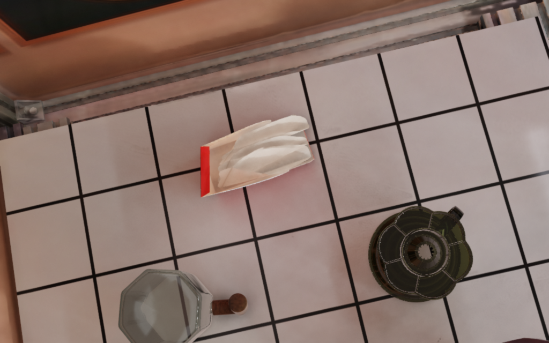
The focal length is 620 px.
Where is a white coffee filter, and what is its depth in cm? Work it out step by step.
Location: (272, 159)
Opposite edges: (259, 150), (265, 176)
Size in the image = sqrt((265 - 259)^2 + (176 - 150)^2) = 27 px
Real size ≈ 2.9 cm
Distance = focal length * real size / size in the image = 620 * 2.9 / 27 = 66.6 cm
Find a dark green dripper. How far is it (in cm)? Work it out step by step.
Location: (437, 280)
Opposite edges: (411, 206), (427, 301)
Size in the image = sqrt((427 - 411)^2 + (301 - 206)^2) = 96 px
Real size ≈ 10.0 cm
Distance = focal length * real size / size in the image = 620 * 10.0 / 96 = 64.6 cm
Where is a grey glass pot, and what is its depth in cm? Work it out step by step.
Location: (145, 310)
Opposite edges: (119, 306), (248, 306)
Size in the image = 248 - 119 = 129 px
Real size ≈ 13.4 cm
Distance = focal length * real size / size in the image = 620 * 13.4 / 129 = 64.4 cm
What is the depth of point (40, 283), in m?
0.756
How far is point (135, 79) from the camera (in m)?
0.852
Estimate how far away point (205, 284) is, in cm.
74.2
